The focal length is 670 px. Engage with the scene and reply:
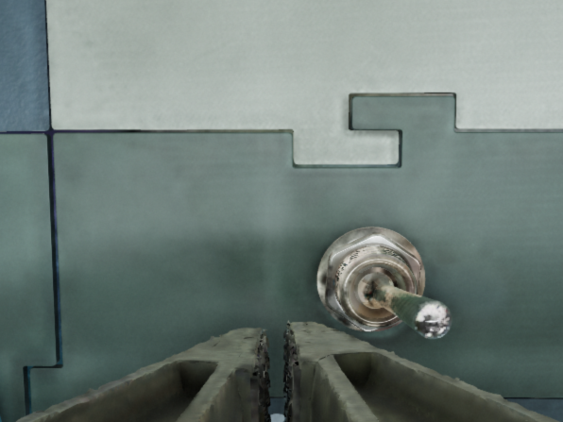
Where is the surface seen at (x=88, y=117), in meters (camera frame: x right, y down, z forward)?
(-0.030, -0.014, 0.104)

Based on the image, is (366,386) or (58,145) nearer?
(366,386)

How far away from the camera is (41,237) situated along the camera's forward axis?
0.11 metres

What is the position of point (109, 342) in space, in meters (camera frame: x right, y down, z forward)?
(-0.028, 0.021, 0.108)

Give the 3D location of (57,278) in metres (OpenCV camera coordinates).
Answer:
(-0.036, 0.011, 0.108)

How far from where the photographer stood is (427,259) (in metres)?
0.10

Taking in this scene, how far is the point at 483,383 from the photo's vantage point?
0.11 metres

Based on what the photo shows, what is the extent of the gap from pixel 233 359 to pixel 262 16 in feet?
0.18

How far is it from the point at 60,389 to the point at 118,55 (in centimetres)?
5.4

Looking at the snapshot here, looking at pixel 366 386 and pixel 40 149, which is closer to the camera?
pixel 366 386

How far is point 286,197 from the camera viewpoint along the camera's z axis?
0.343ft

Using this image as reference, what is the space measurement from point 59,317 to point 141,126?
0.112ft

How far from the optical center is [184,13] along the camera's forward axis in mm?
102

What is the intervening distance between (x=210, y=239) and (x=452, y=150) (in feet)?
0.13

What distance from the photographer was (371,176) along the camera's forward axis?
0.10 metres

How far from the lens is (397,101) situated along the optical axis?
10.3 cm

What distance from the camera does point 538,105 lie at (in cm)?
10.3

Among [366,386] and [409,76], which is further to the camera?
[409,76]

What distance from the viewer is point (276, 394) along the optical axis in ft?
0.35
